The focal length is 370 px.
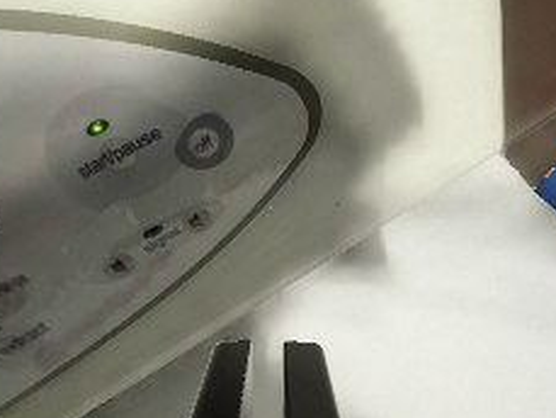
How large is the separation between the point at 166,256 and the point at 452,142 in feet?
0.399

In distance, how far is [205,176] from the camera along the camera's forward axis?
12.0 cm

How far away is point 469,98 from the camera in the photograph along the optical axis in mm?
143

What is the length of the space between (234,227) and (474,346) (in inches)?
3.82

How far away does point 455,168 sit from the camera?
16.2 centimetres

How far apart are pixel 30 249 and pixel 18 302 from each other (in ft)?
0.064

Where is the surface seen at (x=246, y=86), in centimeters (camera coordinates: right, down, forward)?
(-1.0, -4.0, 10.8)

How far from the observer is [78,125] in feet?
0.319

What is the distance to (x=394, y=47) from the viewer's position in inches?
4.68

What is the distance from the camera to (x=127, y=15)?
8.7cm

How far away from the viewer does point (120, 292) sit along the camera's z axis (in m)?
0.133

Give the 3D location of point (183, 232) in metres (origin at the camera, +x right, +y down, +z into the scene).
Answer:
(-0.033, 0.004, 0.129)

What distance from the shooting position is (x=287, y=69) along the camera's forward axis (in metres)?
0.109

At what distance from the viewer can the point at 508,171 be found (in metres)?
0.167

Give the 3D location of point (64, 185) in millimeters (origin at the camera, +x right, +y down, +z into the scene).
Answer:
(-62, -9, 105)
